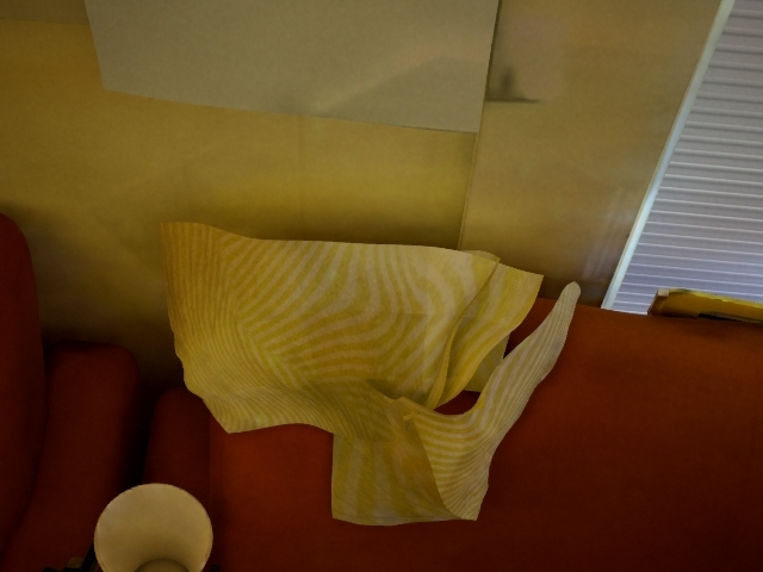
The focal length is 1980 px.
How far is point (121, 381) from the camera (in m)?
1.659
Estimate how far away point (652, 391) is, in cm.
141.2
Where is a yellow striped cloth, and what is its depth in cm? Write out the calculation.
Pixel: (389, 318)
Endpoints: (182, 364), (529, 398)
Size in pixels = sqrt((529 - 182)^2 + (398 - 364)^2) = 349 px
Actual size: about 24.9 cm
Distance = focal length * actual size / size in pixels = 1980 * 24.9 / 349 = 141.3 cm
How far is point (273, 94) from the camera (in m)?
1.163
